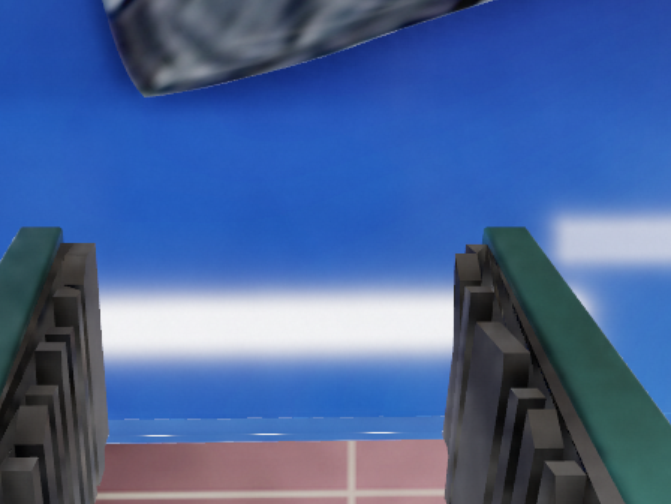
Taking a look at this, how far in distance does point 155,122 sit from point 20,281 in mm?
165

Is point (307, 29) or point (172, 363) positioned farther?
point (172, 363)

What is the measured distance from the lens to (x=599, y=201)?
0.253 meters

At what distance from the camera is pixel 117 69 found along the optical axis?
235mm

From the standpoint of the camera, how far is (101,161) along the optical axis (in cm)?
23.9

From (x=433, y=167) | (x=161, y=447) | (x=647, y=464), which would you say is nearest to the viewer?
(x=647, y=464)

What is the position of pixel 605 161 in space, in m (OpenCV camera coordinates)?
(0.069, -0.024, 0.252)

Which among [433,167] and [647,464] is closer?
[647,464]

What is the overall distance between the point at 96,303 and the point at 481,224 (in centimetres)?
17.4

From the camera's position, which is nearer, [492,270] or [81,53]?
[492,270]

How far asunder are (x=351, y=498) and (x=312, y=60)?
0.985 m

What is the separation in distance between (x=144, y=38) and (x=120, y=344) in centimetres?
8.1

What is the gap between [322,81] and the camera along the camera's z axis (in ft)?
0.791

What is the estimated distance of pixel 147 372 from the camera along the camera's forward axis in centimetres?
25.1

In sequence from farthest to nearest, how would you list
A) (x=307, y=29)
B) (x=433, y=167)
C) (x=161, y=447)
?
(x=161, y=447)
(x=433, y=167)
(x=307, y=29)

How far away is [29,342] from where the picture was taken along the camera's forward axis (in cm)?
7.1

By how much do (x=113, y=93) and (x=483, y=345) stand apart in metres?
0.179

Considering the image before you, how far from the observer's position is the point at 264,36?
22.4cm

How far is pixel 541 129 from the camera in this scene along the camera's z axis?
248 mm

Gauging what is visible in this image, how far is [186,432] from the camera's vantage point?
0.842ft

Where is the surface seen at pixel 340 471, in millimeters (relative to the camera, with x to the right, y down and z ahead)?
(5, 265, 1154)

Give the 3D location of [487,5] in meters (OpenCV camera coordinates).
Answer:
(0.038, -0.062, 0.241)

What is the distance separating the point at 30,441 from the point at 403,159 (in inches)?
7.52
